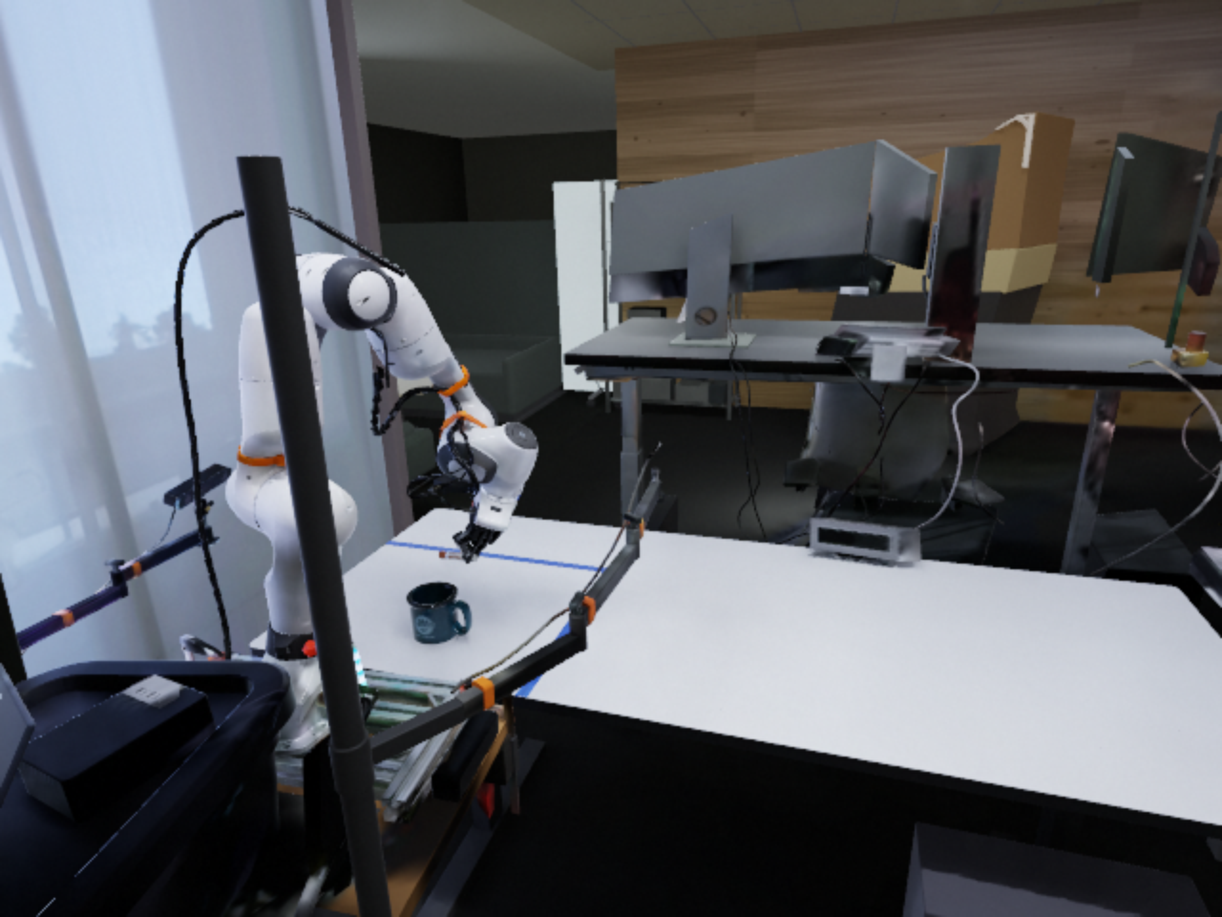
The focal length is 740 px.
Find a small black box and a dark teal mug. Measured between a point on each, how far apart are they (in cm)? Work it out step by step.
Small black box: pixel (90, 742), depth ≈ 79.0 cm
Dark teal mug: pixel (430, 627), depth ≈ 148.0 cm
Difference across the image ≈ 19.9 cm
Depth difference = 148.0 - 79.0 = 69.0 cm
Straight-line distance = sqrt(difference across the image^2 + depth difference^2) = sqrt(19.9^2 + 69.0^2) = 71.8 cm
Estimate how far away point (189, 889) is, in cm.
80.0
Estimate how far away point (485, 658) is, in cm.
144.7
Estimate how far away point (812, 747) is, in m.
1.187
